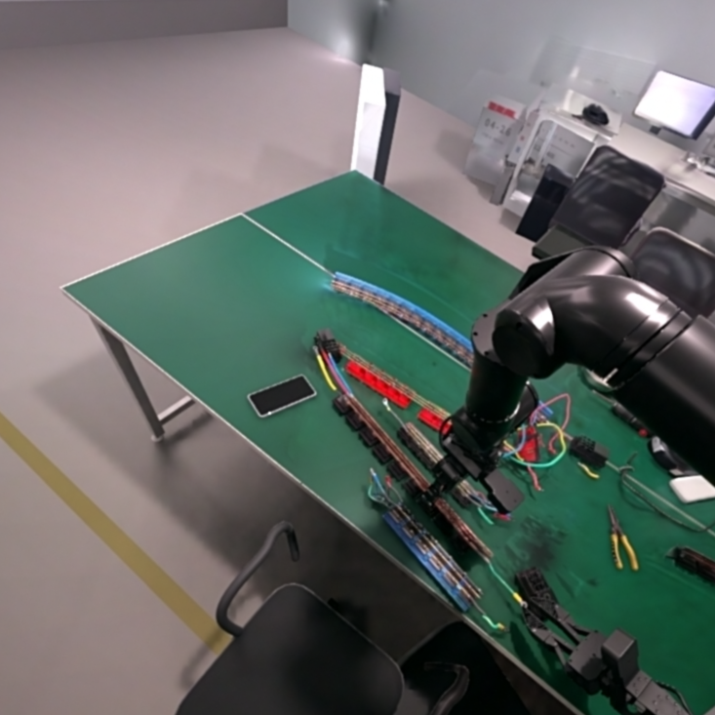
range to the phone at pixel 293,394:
103.0 cm.
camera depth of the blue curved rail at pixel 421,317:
124.3 cm.
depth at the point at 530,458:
92.7 cm.
